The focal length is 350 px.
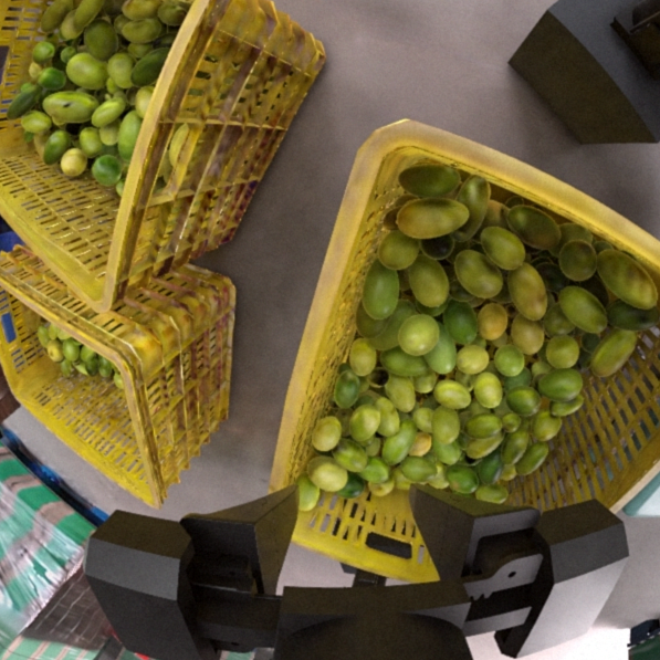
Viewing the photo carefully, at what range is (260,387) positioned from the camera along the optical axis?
666mm

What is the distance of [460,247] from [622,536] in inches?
13.03

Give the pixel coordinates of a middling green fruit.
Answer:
[522,398]

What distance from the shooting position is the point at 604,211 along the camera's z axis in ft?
0.509

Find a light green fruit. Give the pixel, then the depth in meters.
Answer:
(423, 336), 0.365 meters

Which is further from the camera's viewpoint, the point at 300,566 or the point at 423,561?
the point at 300,566

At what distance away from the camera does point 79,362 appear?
66.3cm

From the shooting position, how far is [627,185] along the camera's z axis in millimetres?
327

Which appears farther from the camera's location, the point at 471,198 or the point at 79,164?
the point at 79,164

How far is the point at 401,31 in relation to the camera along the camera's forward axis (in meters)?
0.331

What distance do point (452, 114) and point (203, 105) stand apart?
0.975 feet

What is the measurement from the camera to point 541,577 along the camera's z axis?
7.8cm

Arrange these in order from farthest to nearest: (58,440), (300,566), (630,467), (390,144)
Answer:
(58,440) > (300,566) > (630,467) > (390,144)

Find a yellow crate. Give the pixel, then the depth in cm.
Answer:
(212, 310), 52.9 cm

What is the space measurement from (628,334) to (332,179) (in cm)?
42.0

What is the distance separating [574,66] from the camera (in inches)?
7.79

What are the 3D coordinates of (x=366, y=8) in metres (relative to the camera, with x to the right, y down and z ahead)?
(0.046, -0.420, 0.325)

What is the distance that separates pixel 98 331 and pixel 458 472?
0.541 metres

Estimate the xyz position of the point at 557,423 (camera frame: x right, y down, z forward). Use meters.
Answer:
(0.302, 0.125, 0.391)

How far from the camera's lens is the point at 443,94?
0.359 m
